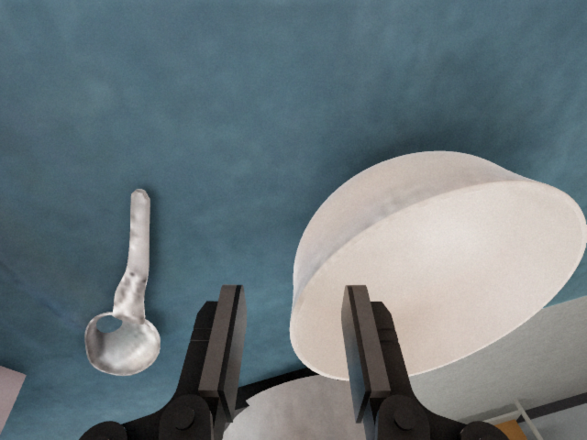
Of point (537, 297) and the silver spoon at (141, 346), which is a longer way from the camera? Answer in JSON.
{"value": "silver spoon at (141, 346)"}
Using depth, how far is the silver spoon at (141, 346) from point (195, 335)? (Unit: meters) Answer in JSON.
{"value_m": 0.135}
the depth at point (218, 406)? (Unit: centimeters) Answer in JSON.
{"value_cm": 9.1}
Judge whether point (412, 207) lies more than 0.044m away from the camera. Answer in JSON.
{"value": true}
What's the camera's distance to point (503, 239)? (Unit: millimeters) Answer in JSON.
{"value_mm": 169}
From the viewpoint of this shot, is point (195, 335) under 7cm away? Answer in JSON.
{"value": false}
